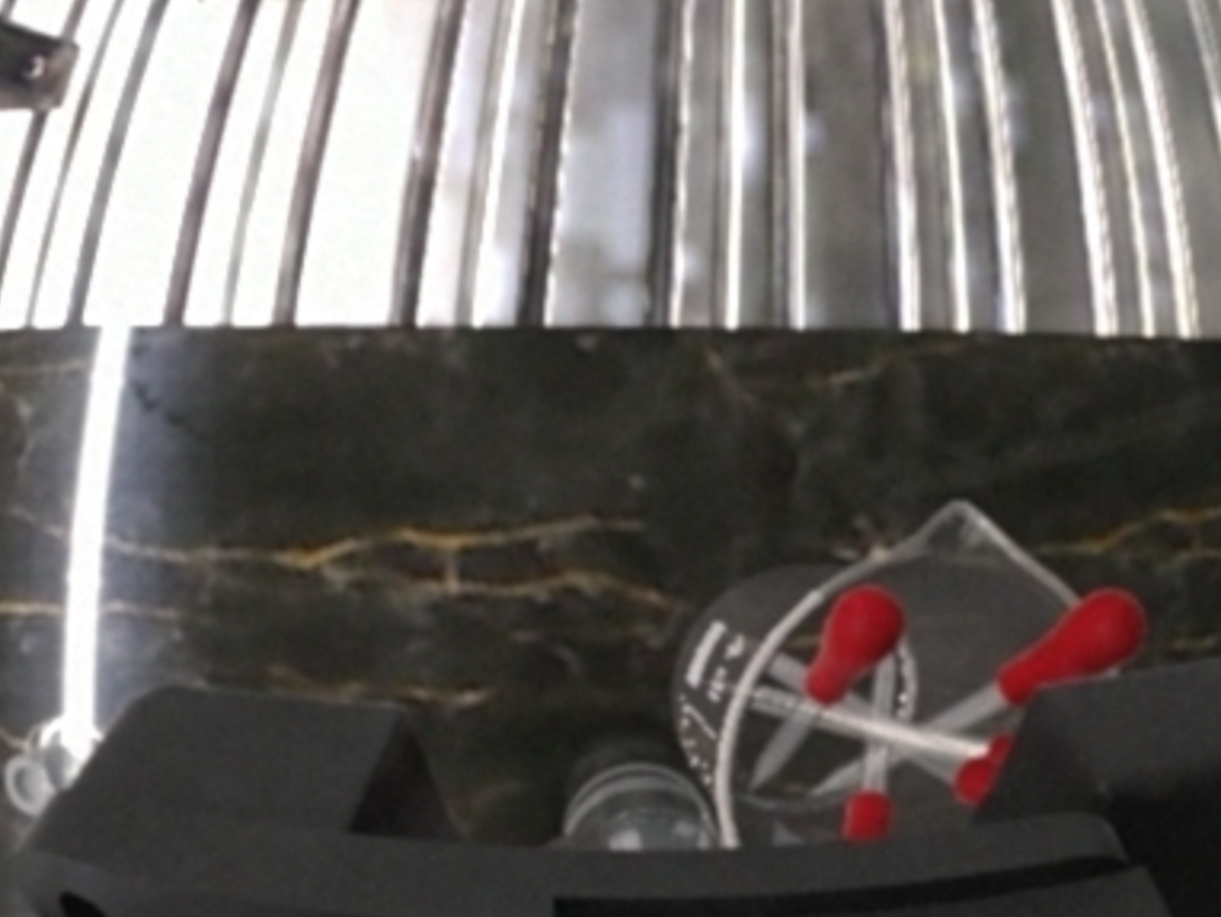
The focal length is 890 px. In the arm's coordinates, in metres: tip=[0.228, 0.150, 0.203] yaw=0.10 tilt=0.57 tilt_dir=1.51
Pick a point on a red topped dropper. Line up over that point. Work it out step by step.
Red topped dropper: pixel (880, 723)
Spot straight below the gripper: (644, 730)
Error right in the picture ≈ 0.045 m
Error up in the picture ≈ 0.014 m
Picture right, in the arm's axes = (cos(yaw), sin(yaw)) = (cos(0.10), sin(0.10)) = (0.995, 0.100)
Picture up, in the arm's axes = (-sin(yaw), cos(yaw)) = (-0.100, 0.995)
Move = error right · picture right + error up · picture up = 0.045 · (0.995, 0.100) + 0.014 · (-0.100, 0.995) = (0.043, 0.018) m
Target = tip + move = (0.228, 0.150) + (0.043, 0.018) = (0.271, 0.168) m
Length of the move = √(0.043² + 0.018²) = 0.047 m
Lined up before moving (within 0.02 m)? 0.047 ≥ 0.02, so no
